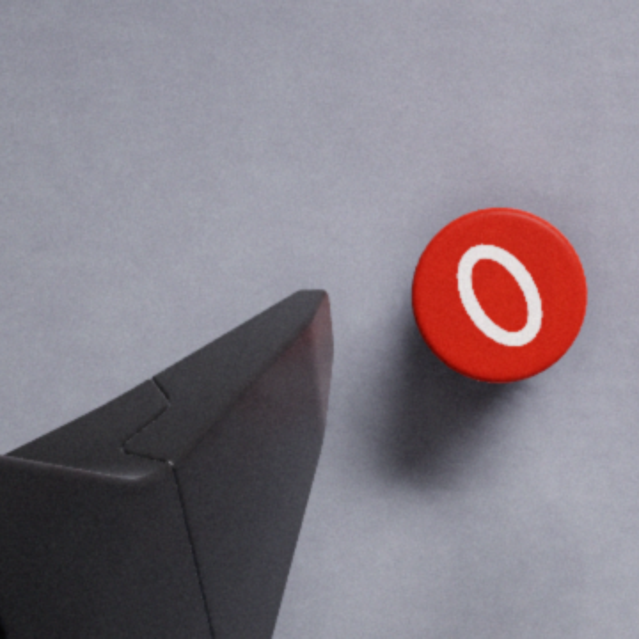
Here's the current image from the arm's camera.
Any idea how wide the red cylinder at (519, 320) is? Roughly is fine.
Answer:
3 cm.
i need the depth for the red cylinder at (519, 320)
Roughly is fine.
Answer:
13 cm.
